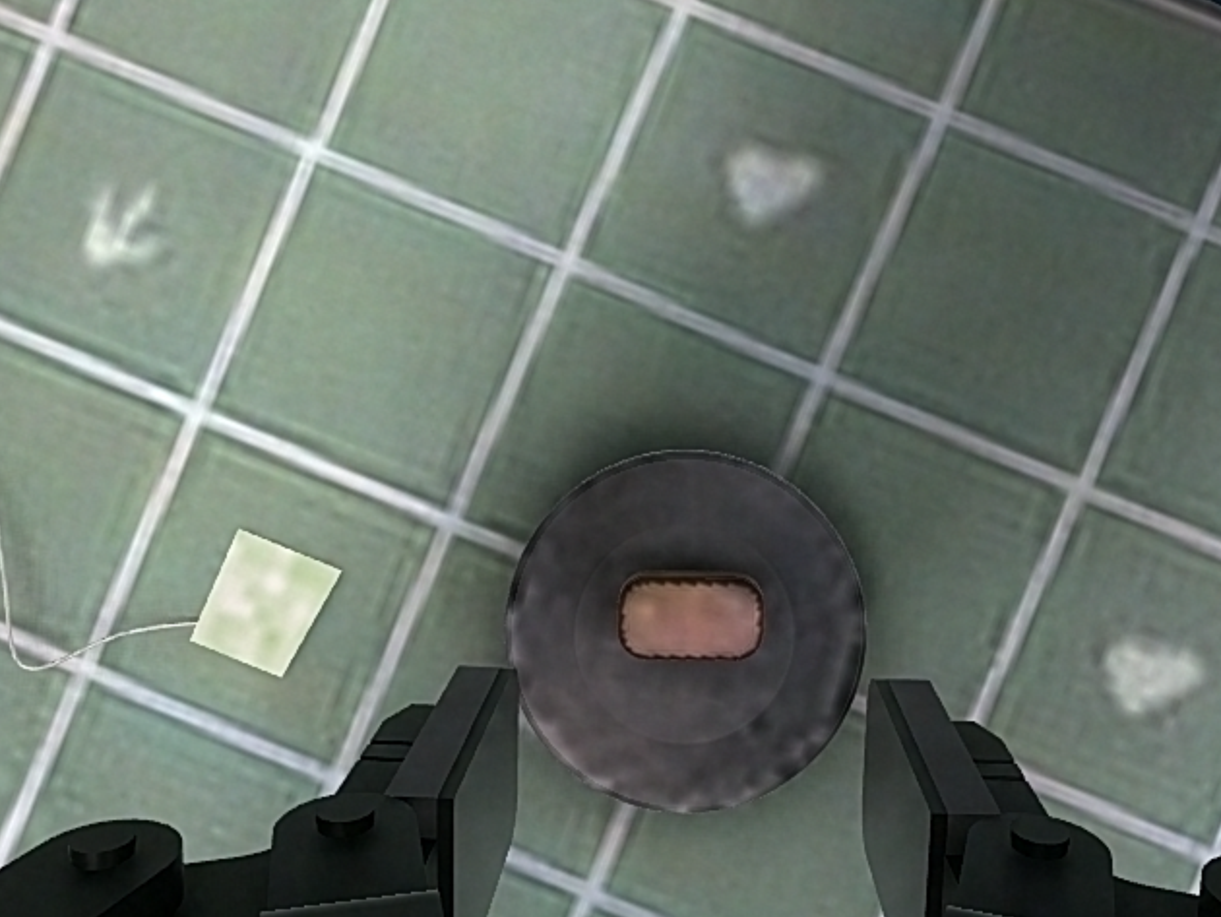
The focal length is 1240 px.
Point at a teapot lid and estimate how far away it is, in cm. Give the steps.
Location: (634, 586)
Edge pixels: (685, 450), (685, 814)
Size in pixels = 814 - 450 = 364 px
Physical size: about 6.0 cm
Distance from the camera = focal length * physical size / size in pixels = 1240 * 6.0 / 364 = 20.4 cm
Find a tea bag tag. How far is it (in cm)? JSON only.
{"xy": [268, 601], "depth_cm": 21.6}
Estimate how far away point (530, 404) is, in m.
0.218
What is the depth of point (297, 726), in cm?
21.8
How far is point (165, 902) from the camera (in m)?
0.099
